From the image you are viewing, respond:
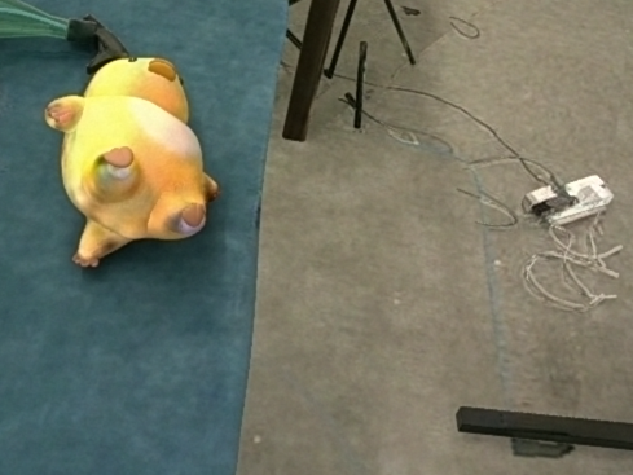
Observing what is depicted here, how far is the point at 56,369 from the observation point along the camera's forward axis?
60.2 cm

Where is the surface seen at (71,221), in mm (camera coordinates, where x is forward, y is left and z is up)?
(688, 210, 15)

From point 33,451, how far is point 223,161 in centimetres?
31.8

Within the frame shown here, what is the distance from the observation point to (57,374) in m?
0.599

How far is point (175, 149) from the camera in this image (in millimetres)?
633

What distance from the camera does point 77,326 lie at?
627 millimetres

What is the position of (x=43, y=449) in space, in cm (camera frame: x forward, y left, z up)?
(56.3, 18.6, -14.3)

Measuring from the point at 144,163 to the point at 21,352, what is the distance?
0.543 ft

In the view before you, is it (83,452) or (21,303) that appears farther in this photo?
(21,303)

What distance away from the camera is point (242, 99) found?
83.3 centimetres

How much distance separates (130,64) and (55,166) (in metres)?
0.116

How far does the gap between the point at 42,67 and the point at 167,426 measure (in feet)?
1.355

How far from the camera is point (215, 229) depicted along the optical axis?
71.3 centimetres

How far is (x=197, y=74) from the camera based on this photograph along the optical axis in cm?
84.4

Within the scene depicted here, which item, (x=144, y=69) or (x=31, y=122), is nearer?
(x=144, y=69)

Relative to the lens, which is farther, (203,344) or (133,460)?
(203,344)

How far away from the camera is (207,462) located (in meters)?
0.579

